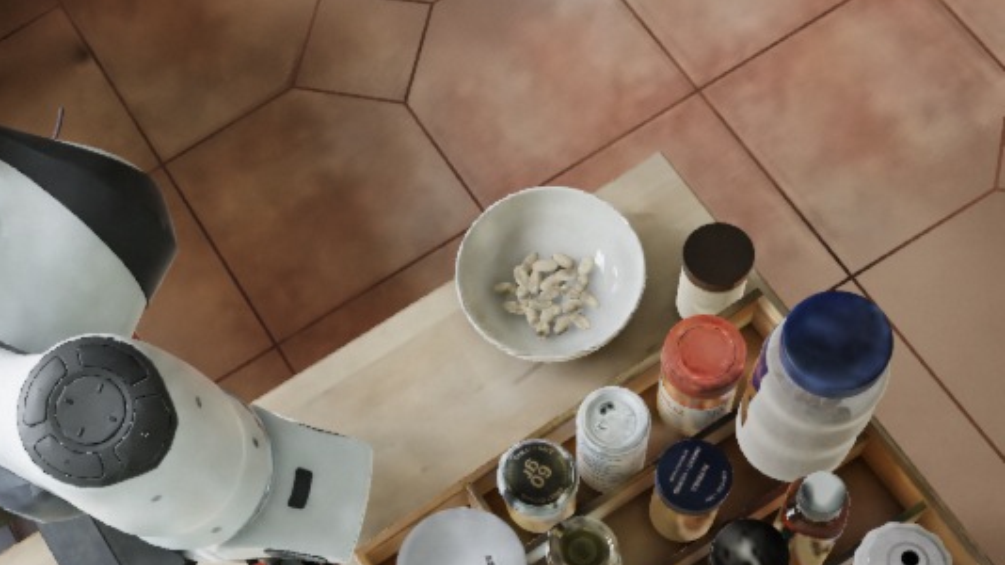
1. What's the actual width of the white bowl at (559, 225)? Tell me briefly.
Somewhere near 5.7 in.
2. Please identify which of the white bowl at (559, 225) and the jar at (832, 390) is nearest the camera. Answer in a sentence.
The jar is closer.
